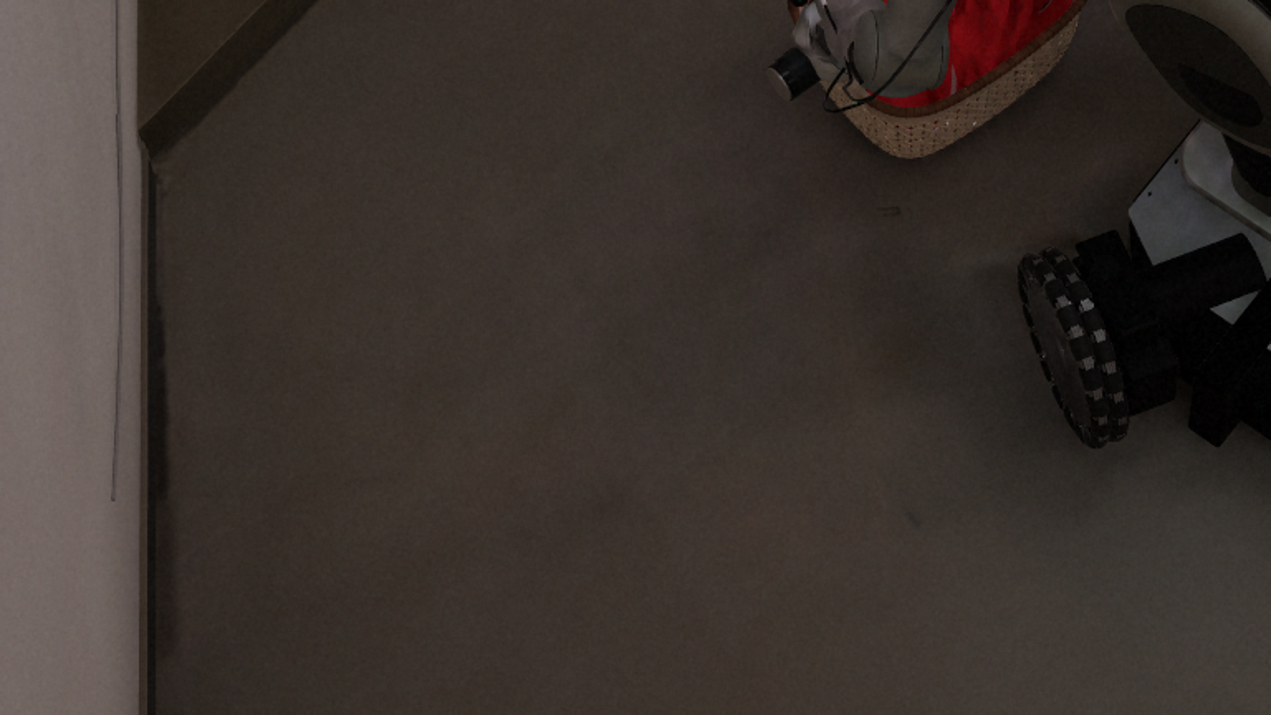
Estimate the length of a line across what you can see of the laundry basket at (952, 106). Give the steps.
True size ≈ 23.0 cm
Edges: (870, 140), (1068, 45)
Apparent size = sqrt((1068 - 870)^2 + (140 - 45)^2) = 220 px
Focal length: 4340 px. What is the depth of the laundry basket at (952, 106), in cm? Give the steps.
Distance = focal length * true size / apparent size = 4340 * 23.0 / 220 = 453.7 cm
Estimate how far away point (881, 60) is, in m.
4.050
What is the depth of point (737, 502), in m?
4.403
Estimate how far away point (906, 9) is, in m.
4.008
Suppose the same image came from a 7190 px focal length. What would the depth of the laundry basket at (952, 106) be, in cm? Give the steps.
Distance = focal length * true size / apparent size = 7190 * 23.0 / 220 = 751.7 cm
